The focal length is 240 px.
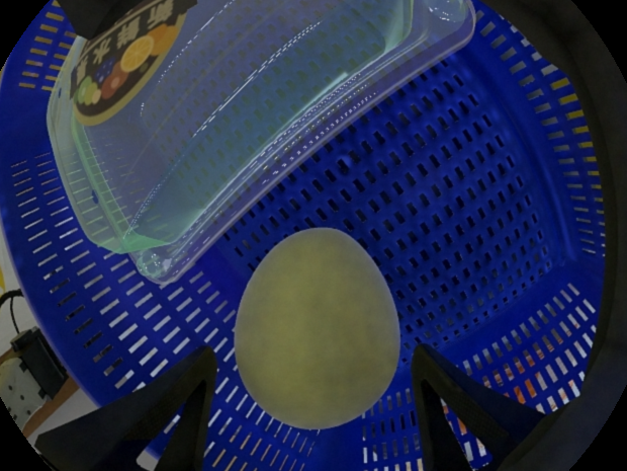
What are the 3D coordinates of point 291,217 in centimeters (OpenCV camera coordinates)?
(-1.1, -0.9, 11.9)

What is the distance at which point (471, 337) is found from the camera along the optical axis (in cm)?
12.3

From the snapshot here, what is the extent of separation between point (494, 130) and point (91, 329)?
0.207 m

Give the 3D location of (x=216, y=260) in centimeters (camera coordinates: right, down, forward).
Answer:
(-6.0, 1.6, 14.1)

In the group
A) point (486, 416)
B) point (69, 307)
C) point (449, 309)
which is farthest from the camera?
point (449, 309)

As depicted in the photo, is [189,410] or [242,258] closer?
[189,410]

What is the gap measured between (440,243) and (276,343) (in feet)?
0.292

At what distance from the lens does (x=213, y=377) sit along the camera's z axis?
8.6 centimetres

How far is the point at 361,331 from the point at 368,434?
11.7 cm

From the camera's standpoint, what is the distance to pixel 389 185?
0.105 m

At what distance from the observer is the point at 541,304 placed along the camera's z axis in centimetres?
9.7

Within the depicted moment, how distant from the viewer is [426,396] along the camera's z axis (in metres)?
0.075

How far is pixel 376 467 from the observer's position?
0.094 m

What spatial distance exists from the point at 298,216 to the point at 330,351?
2.80 inches

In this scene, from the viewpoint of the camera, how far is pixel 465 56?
8.2 cm

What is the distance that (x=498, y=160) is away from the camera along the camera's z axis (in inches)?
3.53

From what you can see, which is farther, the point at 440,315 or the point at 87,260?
the point at 440,315

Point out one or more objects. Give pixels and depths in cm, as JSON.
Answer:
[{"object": "blue basket", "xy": [480, 62], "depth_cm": 7.9}, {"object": "pale yellow-green fruit", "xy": [289, 309], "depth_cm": 6.7}, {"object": "clear plastic container", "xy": [349, 52], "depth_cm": 4.8}]
